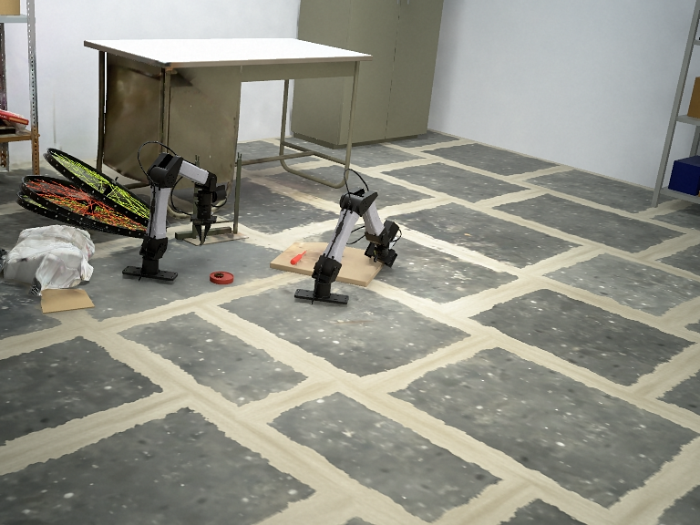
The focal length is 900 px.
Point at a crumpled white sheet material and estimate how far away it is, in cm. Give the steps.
Pixel: (36, 251)
Edge pixels: (6, 260), (88, 260)
Span in pixels = 88 − 6 = 82 px
True span ≈ 28.4 cm
Depth = focal length × true span ÷ span in pixels = 900 × 28.4 ÷ 82 = 311.7 cm
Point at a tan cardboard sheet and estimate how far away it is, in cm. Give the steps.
Pixel: (52, 304)
Edge pixels: (41, 301), (88, 295)
Span in pixels = √((88 − 41)² + (301 − 295)²) = 47 px
True span ≈ 16.2 cm
Depth = focal length × true span ÷ span in pixels = 900 × 16.2 ÷ 47 = 310.2 cm
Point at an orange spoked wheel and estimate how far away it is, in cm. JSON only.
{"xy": [83, 219], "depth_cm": 338.3}
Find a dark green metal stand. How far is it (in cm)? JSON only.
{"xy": [223, 235], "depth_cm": 394.1}
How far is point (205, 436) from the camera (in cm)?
239.8
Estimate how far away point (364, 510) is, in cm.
215.4
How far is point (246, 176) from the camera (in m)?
4.941
